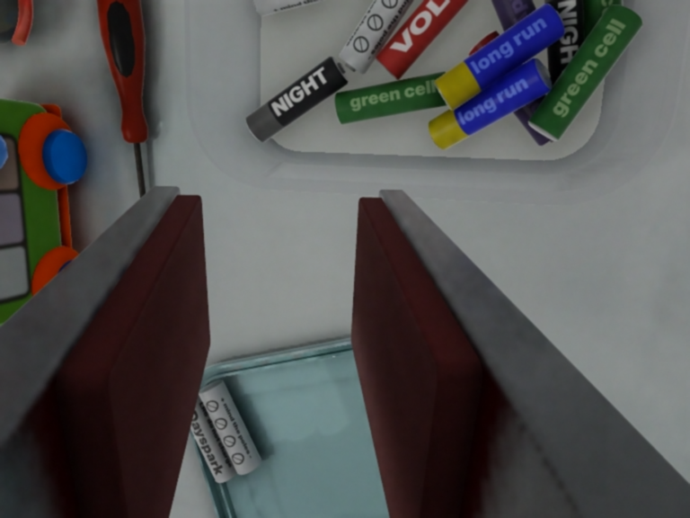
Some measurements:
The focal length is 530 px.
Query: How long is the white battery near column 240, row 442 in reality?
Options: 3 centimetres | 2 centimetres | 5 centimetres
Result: 5 centimetres
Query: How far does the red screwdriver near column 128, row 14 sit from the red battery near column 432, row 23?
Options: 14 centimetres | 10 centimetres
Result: 14 centimetres
